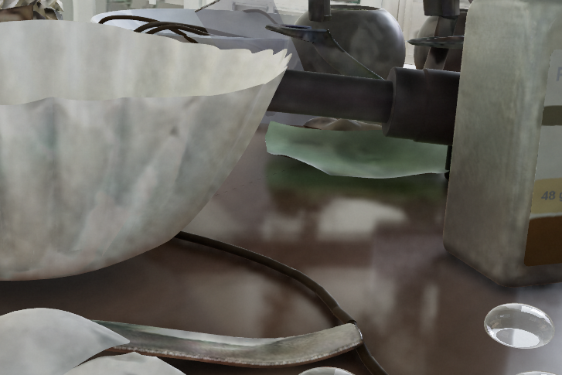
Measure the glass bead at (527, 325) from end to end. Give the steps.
Real size ≈ 1.9 cm
Edge pixels: (483, 325), (554, 325)
Size in pixels = 554 − 483 = 71 px
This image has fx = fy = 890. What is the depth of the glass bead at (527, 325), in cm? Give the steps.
Distance = focal length × real size ÷ size in pixels = 890 × 1.9 ÷ 71 = 23.8 cm
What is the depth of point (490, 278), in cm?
28.8
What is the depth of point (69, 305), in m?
0.253
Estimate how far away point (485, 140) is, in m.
0.280
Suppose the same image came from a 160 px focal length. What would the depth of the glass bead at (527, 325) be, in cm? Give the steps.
Distance = focal length × real size ÷ size in pixels = 160 × 1.9 ÷ 71 = 4.3 cm
